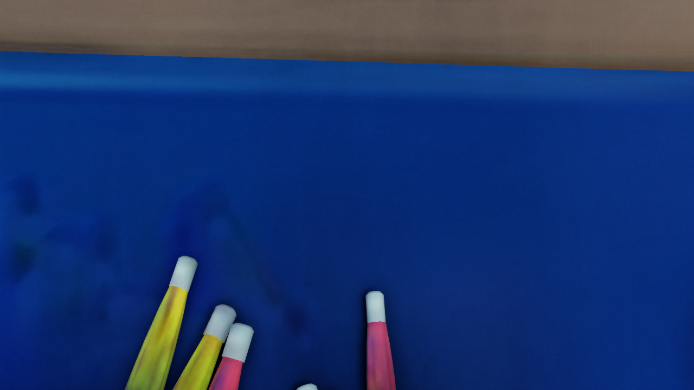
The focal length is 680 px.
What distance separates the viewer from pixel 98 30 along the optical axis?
172 mm

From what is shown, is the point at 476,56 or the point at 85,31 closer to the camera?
the point at 85,31

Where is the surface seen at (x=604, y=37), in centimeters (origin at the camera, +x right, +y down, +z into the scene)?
(7.0, -4.3, 18.6)

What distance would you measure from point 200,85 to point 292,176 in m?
0.036

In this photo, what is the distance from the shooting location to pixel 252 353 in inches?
6.67

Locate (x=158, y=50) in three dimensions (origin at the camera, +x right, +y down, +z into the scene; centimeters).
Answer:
(-5.1, -3.9, 18.4)

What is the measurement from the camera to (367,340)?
168 millimetres

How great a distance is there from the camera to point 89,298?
16.8 cm

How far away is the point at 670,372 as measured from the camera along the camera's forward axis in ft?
0.598

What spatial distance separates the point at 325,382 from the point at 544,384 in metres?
0.057

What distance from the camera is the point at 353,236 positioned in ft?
0.593

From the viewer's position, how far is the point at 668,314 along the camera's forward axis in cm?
18.6

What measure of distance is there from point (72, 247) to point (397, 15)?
0.100 meters

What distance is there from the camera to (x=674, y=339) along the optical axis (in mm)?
185

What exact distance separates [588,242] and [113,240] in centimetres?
12.7

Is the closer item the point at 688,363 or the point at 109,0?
the point at 109,0
